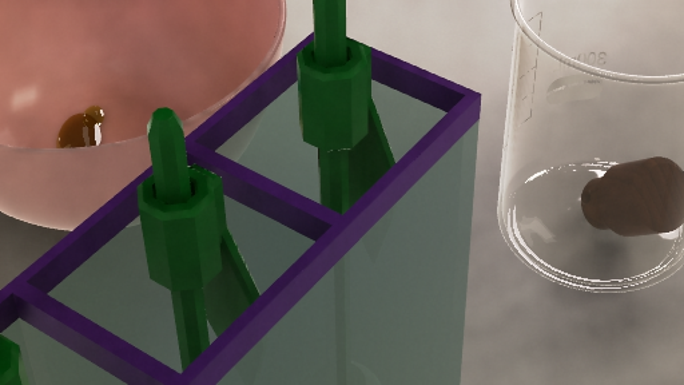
Depth comparison between point (x=64, y=171) and point (x=199, y=19): which is farther? point (x=199, y=19)
Does point (x=56, y=237) lie farther from the camera than point (x=183, y=333)? Yep.
Point (x=98, y=242) — depth? Use cm. 31.3
Camera distance of point (x=523, y=364)? Use cm. 47.1
i need the depth for point (x=469, y=294)
Use cm. 49.5
